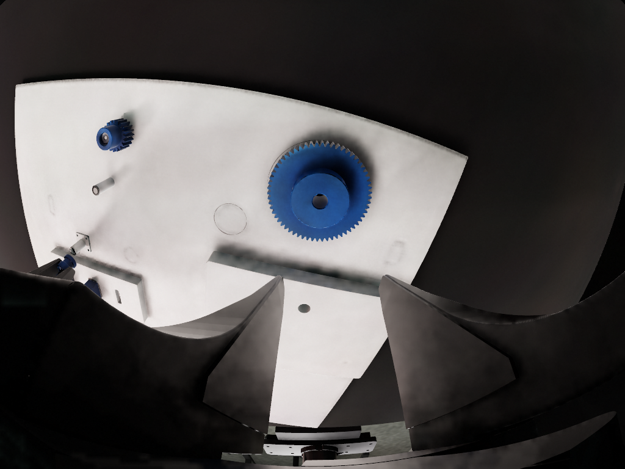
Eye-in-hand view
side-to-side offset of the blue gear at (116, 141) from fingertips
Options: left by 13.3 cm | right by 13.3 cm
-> left by 13.3 cm
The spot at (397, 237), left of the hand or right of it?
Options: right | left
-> right
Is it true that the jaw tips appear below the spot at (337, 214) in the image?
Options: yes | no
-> yes
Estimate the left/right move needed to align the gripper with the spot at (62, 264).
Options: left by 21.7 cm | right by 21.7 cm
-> left by 21.7 cm
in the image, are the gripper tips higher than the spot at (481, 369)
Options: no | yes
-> yes
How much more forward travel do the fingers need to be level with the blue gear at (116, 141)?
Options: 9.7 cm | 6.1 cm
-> 6.1 cm
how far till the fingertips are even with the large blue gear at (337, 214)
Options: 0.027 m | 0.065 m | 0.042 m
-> 0.042 m
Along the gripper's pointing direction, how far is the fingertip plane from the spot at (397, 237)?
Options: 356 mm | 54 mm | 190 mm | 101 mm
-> 54 mm
